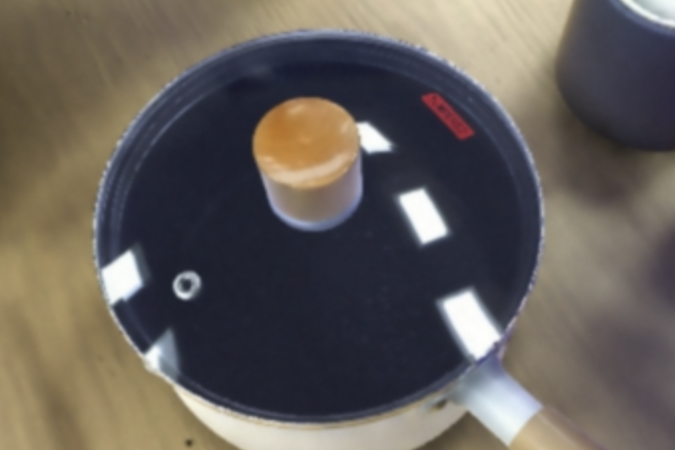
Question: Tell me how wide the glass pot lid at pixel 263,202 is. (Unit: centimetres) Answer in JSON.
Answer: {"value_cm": 17.0}

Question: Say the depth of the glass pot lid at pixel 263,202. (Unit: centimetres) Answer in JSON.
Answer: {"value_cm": 33.3}

